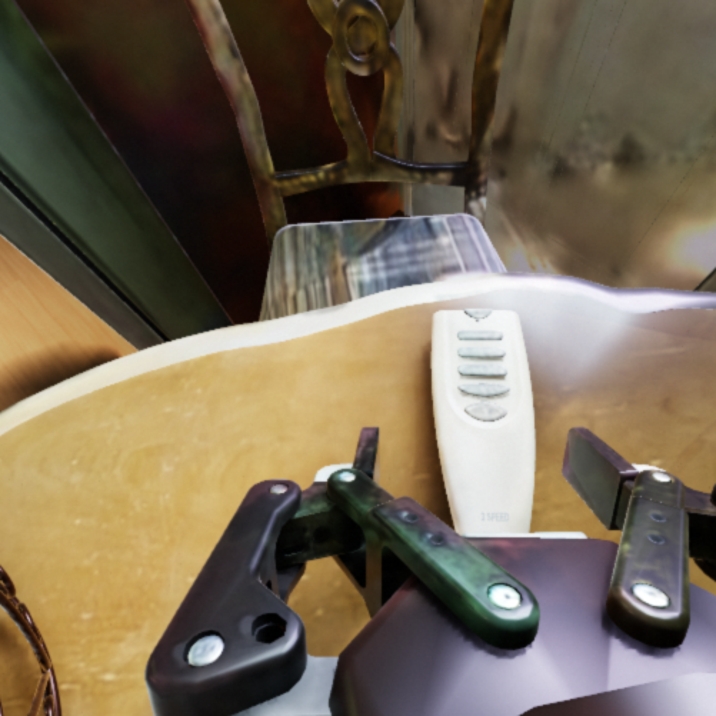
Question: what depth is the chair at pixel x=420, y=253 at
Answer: The chair at pixel x=420, y=253 lies at roughly 67.4 centimetres from the camera.

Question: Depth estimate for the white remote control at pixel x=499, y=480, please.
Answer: Seen from the camera, the white remote control at pixel x=499, y=480 lies at a depth of 16.7 centimetres.

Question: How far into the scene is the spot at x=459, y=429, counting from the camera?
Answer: The distance from the camera to the spot at x=459, y=429 is 18.2 centimetres.

